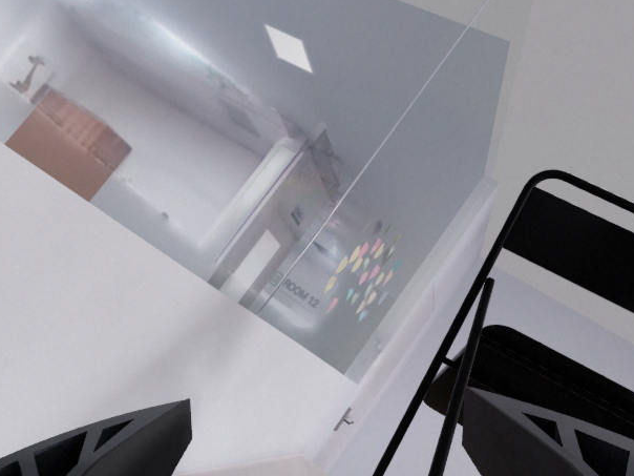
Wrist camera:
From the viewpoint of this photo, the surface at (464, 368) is 736mm away.
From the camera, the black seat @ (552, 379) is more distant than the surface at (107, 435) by 682mm.
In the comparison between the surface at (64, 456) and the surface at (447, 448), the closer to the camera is the surface at (64, 456).
